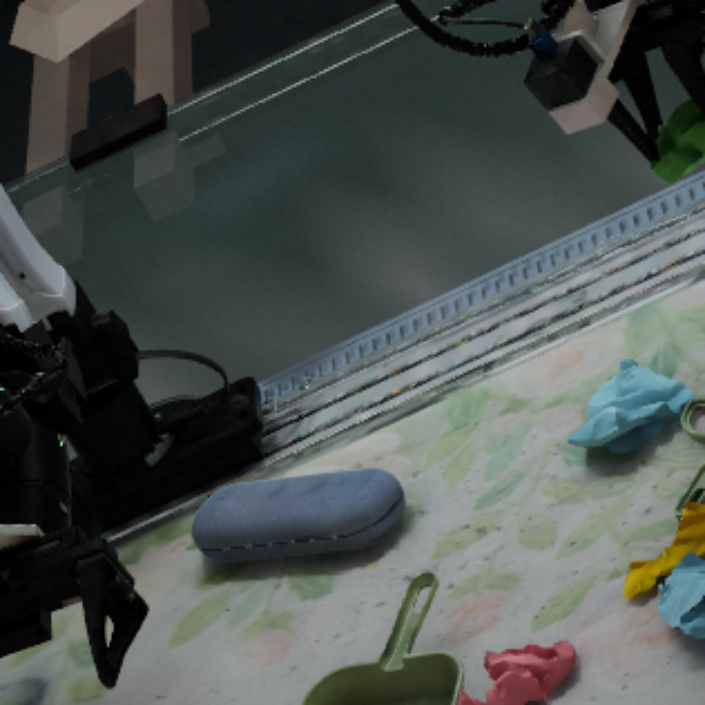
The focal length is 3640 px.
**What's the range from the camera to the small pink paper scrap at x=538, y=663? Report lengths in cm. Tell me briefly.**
Maybe 218 centimetres.

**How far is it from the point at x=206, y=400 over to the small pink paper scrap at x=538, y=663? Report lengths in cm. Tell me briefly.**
It's about 53 centimetres.

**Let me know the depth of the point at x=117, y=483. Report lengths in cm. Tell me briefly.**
The point at x=117, y=483 sits about 259 centimetres away.

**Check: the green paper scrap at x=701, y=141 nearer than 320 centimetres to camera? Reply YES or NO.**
YES.

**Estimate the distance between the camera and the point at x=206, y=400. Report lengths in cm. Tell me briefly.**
That's 264 centimetres.

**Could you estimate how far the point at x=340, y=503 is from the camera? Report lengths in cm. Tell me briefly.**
Estimated at 241 centimetres.

